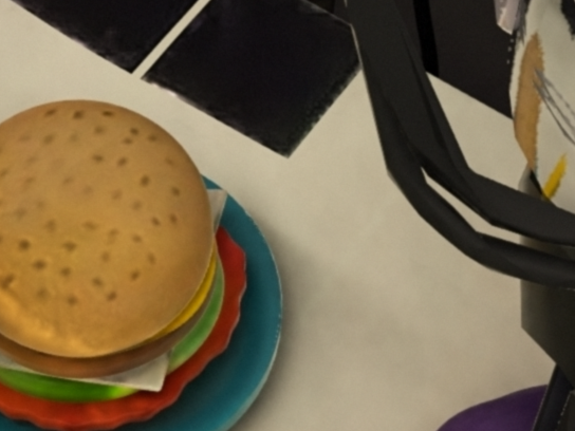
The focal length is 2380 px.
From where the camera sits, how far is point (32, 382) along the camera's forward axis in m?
0.591

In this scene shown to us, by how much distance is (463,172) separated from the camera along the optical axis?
36.7cm

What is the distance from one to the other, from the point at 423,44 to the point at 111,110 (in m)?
0.448

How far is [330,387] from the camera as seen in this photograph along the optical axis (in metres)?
0.627

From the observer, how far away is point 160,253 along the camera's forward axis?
1.867 ft

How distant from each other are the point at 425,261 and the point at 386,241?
0.48 inches

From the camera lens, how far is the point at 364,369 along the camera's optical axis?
631 mm

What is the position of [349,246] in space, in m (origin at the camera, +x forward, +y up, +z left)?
(0.652, -0.009, -0.017)

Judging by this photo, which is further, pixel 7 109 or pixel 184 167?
pixel 7 109

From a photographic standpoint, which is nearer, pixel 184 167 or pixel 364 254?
pixel 184 167

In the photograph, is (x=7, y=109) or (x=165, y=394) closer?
(x=165, y=394)

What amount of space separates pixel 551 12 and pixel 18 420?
26.5cm

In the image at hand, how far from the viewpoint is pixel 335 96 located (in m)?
0.680

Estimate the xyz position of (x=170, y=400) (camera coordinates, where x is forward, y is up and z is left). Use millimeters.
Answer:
(599, -47, 29)

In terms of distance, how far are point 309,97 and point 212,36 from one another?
0.035 meters

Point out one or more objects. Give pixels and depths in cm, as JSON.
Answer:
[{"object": "toy hamburger", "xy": [38, 255], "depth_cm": 56.5}, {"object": "lettuce leaf", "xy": [65, 388], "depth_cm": 59.1}, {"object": "cheese slice", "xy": [198, 297], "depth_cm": 58.0}]

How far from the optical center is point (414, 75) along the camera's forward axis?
38.2 centimetres

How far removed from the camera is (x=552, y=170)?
40.2cm
